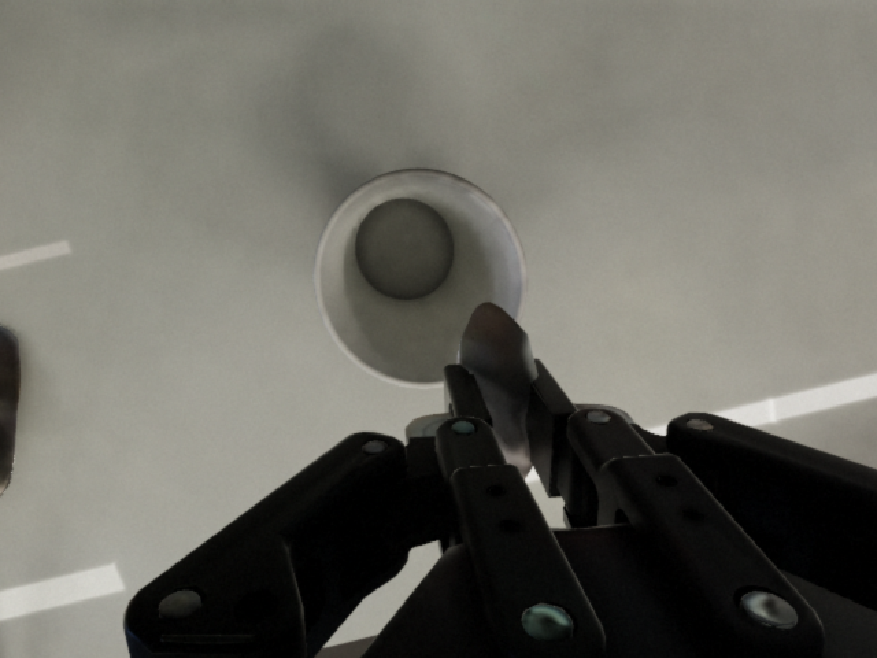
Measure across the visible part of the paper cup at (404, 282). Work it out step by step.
Real span ~ 8.6 cm
Opposite edges: (333, 341), (499, 205)
Span in the image = sqrt((499 - 333)**2 + (341 - 205)**2) = 215 px
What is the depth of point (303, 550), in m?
0.09
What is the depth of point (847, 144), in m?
0.35
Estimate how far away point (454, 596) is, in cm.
8.1
